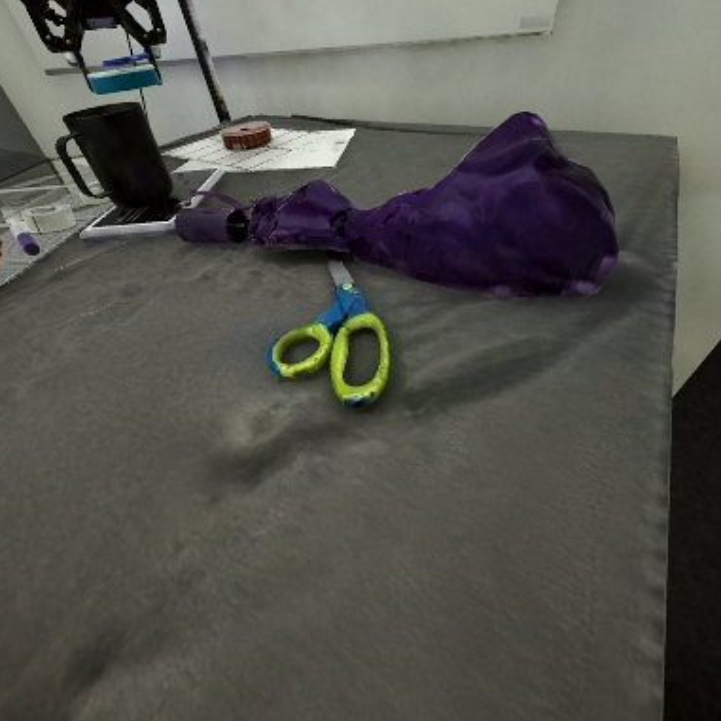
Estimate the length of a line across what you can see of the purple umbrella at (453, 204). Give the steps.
Real span ≈ 40.2 cm
Endpoints: (175, 204), (610, 204)
Apparent span = 610 - 175 = 435 px
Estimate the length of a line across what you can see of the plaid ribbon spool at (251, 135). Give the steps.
Real span ≈ 9.2 cm
Endpoints: (221, 141), (270, 132)
Apparent span = √((270 - 221)² + (141 - 132)²) = 50 px
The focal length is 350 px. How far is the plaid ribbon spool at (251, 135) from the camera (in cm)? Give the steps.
Depth = focal length × real span / apparent span = 350 × 9.2 / 50 = 64.4 cm
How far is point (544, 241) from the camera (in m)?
0.254
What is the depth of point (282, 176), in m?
0.541
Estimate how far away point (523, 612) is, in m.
0.138
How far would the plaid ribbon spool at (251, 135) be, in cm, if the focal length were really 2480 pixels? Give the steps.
Depth = focal length × real span / apparent span = 2480 × 9.2 / 50 = 456.3 cm
